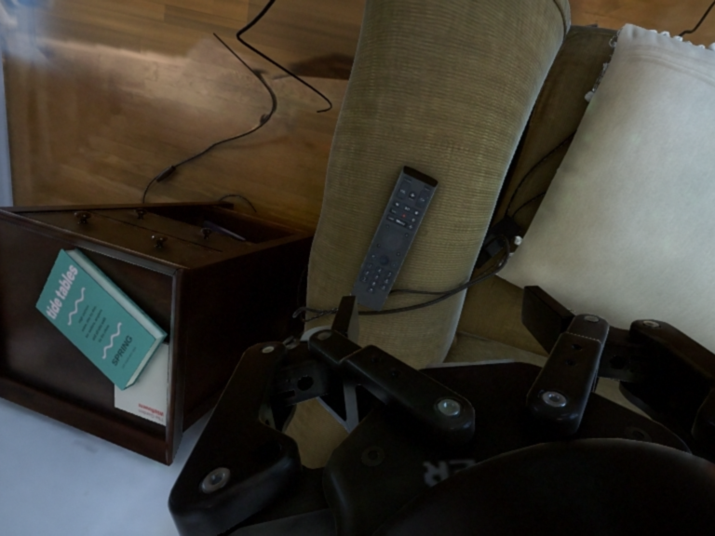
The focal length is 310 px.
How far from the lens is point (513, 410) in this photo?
7.4 cm

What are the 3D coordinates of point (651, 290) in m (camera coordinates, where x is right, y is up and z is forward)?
(0.443, -0.034, 0.398)

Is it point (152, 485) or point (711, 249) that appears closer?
point (711, 249)

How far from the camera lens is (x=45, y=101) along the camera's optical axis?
1486 millimetres

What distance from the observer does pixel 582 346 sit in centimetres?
8.4

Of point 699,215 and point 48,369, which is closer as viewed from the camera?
point 699,215

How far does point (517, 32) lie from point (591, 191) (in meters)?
0.24

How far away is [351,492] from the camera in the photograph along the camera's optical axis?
6.2 cm

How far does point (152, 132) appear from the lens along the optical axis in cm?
135.2

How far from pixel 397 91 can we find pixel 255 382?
35.8 centimetres

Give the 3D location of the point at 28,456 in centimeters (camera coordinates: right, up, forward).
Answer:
(-62.2, -36.7, 71.5)

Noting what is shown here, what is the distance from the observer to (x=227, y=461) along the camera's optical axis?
71 mm

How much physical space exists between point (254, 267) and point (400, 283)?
0.51 m

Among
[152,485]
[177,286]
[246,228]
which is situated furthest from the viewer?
[246,228]

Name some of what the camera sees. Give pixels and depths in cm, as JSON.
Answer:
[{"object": "teal book", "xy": [101, 338], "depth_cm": 65.4}, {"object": "remote", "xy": [418, 184], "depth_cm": 35.6}, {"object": "black cable", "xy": [380, 312], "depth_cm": 42.5}]

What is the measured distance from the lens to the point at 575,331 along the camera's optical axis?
0.320 feet

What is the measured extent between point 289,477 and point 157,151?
1.58 metres

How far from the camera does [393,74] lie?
34.9 centimetres
